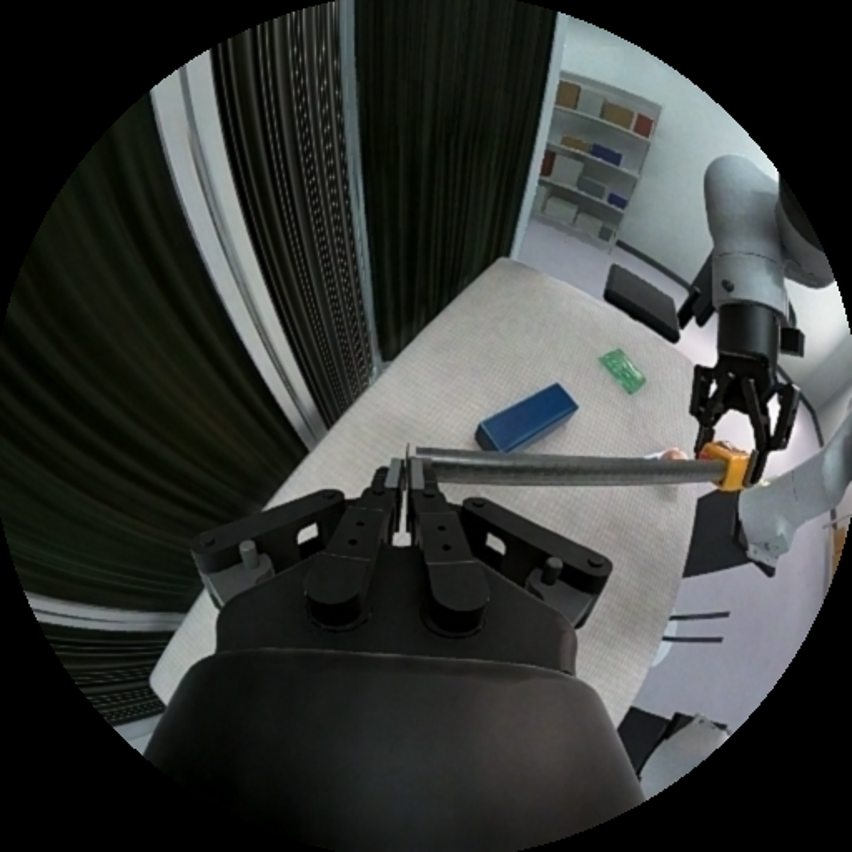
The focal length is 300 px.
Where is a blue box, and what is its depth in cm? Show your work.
Position in the image: (551, 403)
Edge pixels: (516, 402), (537, 442)
Size in the image = √((537 − 516)² + (442 − 402)²) = 45 px
True size ≈ 6.3 cm
Depth = focal length × true size / size in the image = 300 × 6.3 / 45 = 42.0 cm
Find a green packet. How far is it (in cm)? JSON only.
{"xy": [633, 380], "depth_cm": 48.8}
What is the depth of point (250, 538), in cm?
7.2
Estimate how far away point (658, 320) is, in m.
1.021
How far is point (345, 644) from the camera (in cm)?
4.6
